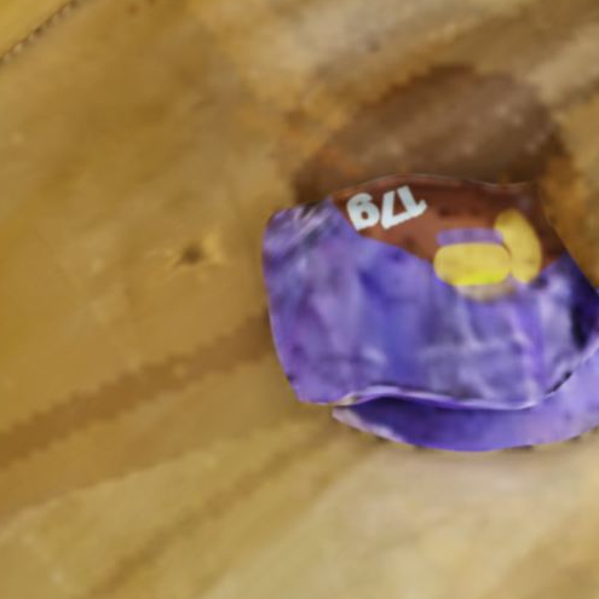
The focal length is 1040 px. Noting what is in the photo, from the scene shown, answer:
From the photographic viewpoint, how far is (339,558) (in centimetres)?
18.2

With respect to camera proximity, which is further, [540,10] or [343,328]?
[540,10]

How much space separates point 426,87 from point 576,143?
0.107 ft

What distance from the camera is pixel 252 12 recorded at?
0.772ft

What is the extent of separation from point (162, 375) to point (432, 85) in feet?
0.267

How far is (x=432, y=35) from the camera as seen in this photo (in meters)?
0.223

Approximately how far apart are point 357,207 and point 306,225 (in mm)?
12

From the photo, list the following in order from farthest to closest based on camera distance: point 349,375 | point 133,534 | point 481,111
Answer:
point 481,111 > point 133,534 > point 349,375

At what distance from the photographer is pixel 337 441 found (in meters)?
0.191

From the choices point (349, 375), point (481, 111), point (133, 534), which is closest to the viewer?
point (349, 375)

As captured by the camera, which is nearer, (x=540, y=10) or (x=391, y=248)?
(x=391, y=248)

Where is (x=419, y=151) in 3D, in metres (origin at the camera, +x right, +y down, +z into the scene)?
(0.024, -0.030, 0.213)

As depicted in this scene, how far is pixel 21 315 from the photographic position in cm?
21.5

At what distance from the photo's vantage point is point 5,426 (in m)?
0.205

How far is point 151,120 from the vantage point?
0.751 ft

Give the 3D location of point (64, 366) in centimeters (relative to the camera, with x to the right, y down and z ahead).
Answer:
(-4.7, 1.3, 20.8)

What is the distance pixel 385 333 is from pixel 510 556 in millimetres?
45

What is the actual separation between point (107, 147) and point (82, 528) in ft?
0.276

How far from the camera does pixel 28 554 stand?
0.193 m

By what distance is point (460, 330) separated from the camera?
0.166m

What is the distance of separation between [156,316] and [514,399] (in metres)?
0.078

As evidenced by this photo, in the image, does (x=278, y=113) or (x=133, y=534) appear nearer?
(x=133, y=534)

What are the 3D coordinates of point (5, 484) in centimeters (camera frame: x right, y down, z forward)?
(-5.7, 3.6, 20.0)
